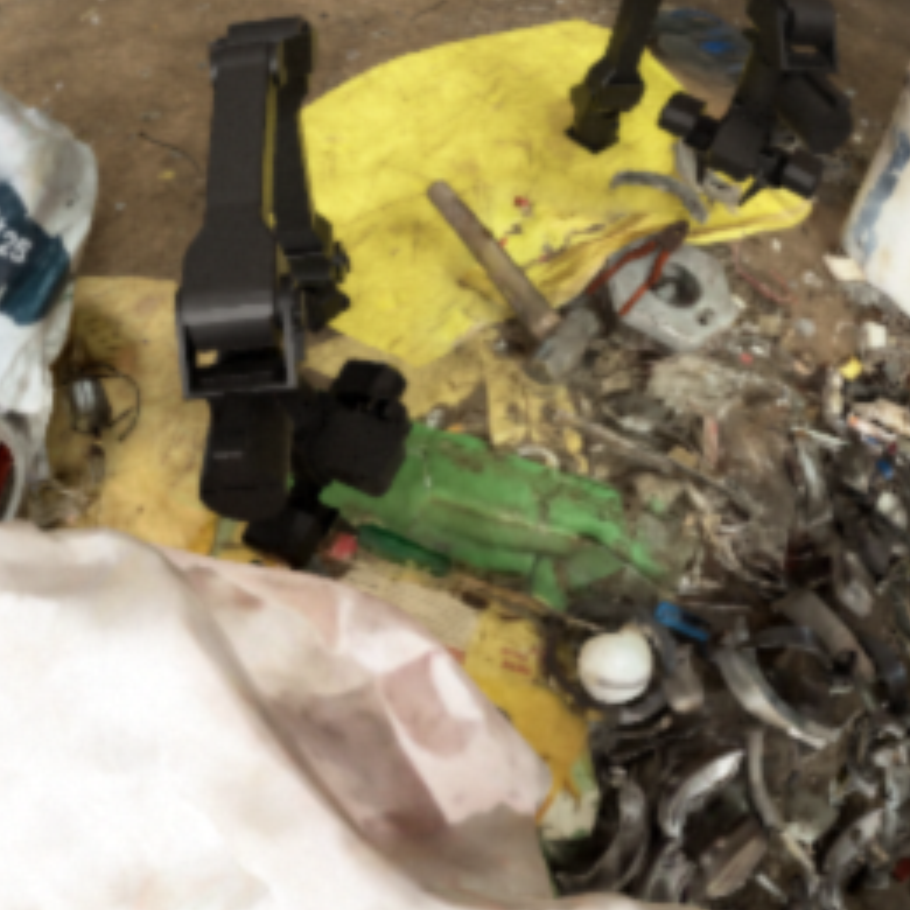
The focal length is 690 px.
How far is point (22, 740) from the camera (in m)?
0.230
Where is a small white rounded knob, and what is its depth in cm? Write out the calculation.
Position in the image: (600, 663)
Endpoints: (581, 680), (650, 653)
Size in pixels = √((650 - 581)² + (680 - 653)²) = 74 px
Actual size ≈ 7.2 cm
Distance from the camera = focal length × actual size / size in pixels = 690 × 7.2 / 74 = 67.1 cm
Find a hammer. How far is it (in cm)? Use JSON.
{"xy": [554, 355], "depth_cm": 76.7}
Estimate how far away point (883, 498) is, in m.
0.745
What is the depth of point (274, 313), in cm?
38.4
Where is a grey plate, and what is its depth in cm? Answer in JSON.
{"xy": [666, 330], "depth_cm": 78.3}
